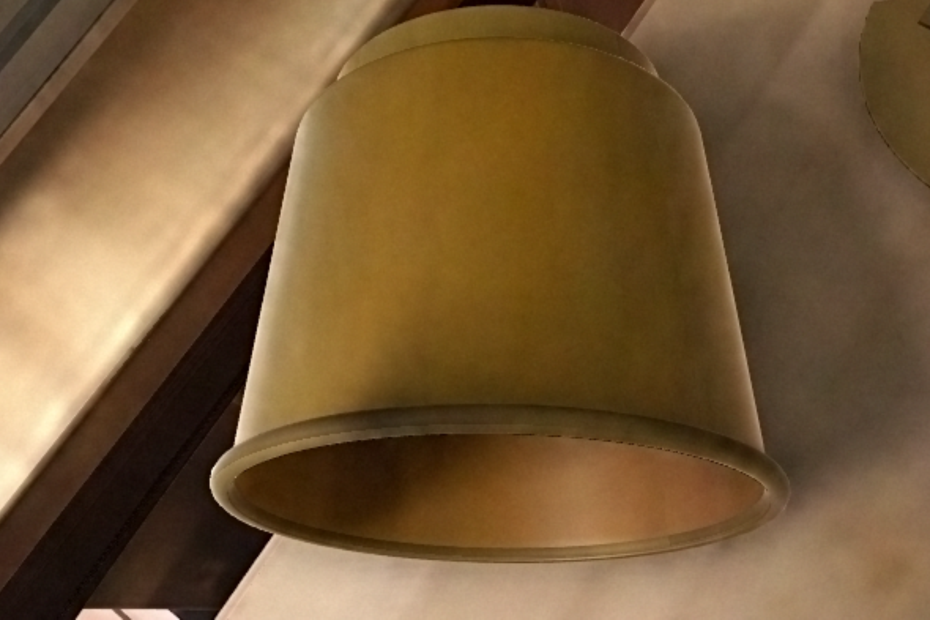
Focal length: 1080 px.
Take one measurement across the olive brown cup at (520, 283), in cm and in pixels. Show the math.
Physical size ≈ 5.6 cm
Opposite edges: (266, 283), (730, 283)
Apparent size = 730 - 266 = 464 px
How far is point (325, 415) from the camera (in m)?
0.112
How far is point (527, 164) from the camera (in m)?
0.123
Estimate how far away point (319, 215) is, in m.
0.130
